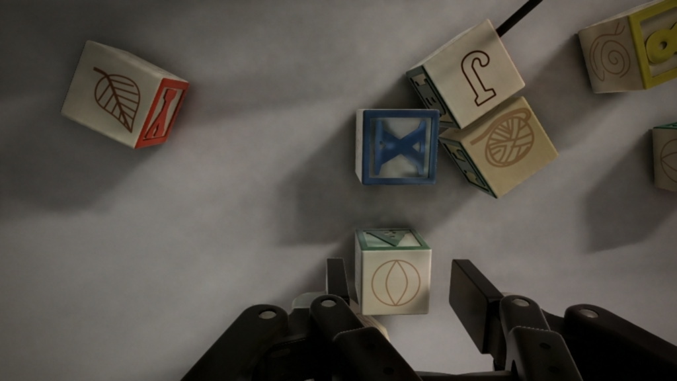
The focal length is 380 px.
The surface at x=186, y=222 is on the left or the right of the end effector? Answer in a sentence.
Horizontally, the surface at x=186, y=222 is offset from the gripper to the left.

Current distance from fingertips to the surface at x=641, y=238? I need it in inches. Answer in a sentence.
Measured from the fingertips, the surface at x=641, y=238 is 5 in away.

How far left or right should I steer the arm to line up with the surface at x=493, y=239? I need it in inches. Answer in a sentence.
Measured sideways from the fingers, the position of the surface at x=493, y=239 is 2 in to the right.

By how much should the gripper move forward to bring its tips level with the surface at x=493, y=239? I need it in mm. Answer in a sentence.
Depth-wise, along the approach, the surface at x=493, y=239 lies in front of the fingers by 25 mm.

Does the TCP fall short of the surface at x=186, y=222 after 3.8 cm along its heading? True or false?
false

